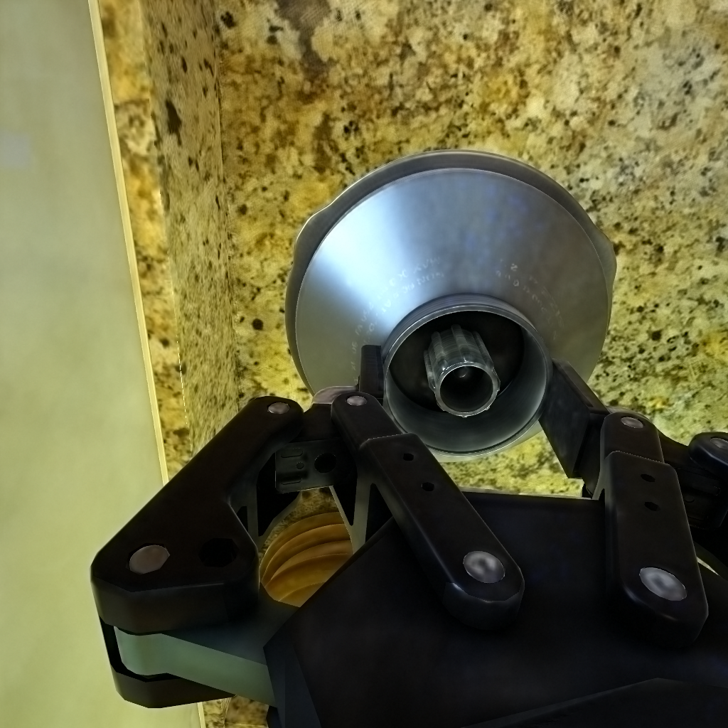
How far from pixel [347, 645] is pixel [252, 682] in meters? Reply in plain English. They're about 0.017m apart.
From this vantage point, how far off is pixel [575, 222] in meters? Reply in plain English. Pixel [575, 222] sits about 0.175m away.
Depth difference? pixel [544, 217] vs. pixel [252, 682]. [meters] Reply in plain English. About 0.100m further away.
